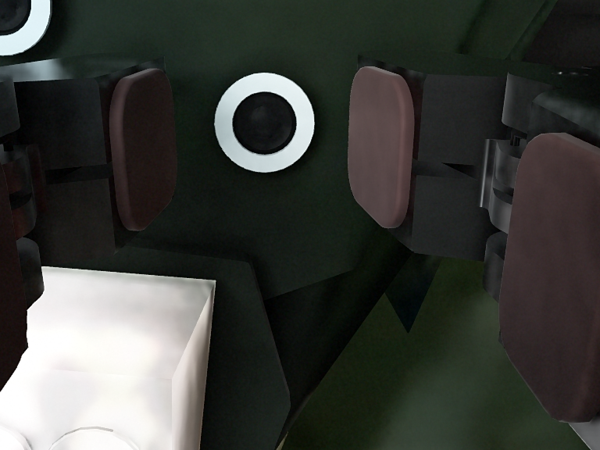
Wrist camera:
> Calculate the distance from the spot at pixel (41, 73) to the spot at pixel (24, 394).
[1] 39 millimeters [2] 186 millimeters [3] 85 millimeters
[3]
> Find the distance between the spot at pixel (24, 394) and the camera.
[1] 152 millimeters [2] 230 millimeters [3] 347 millimeters [4] 101 millimeters
[1]
> Hey, which is nearer the camera, the spot at pixel (516, 213) or the spot at pixel (316, 225)?
[1] the spot at pixel (316, 225) [2] the spot at pixel (516, 213)
[2]
> Tell me whether the spot at pixel (94, 435) is closer to the camera than the spot at pixel (41, 73).
[1] No [2] Yes
[1]
